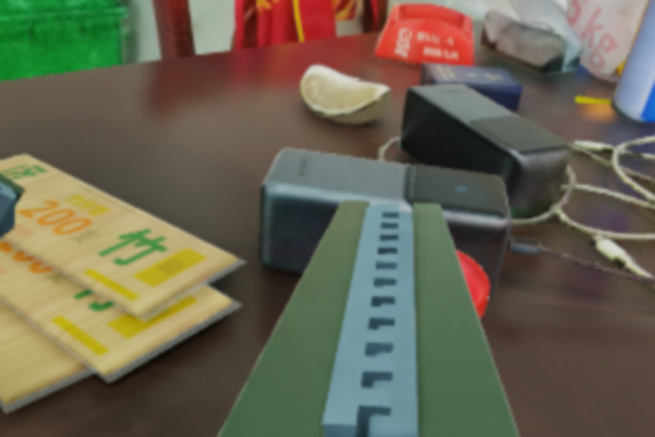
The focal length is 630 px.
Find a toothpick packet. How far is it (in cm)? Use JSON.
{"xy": [51, 209], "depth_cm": 33.2}
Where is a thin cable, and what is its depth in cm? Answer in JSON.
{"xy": [515, 246], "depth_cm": 33.2}
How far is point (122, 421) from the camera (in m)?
0.243
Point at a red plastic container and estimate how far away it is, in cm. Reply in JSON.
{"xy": [429, 34], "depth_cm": 69.4}
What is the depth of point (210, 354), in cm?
28.0
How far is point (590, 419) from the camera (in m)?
0.274
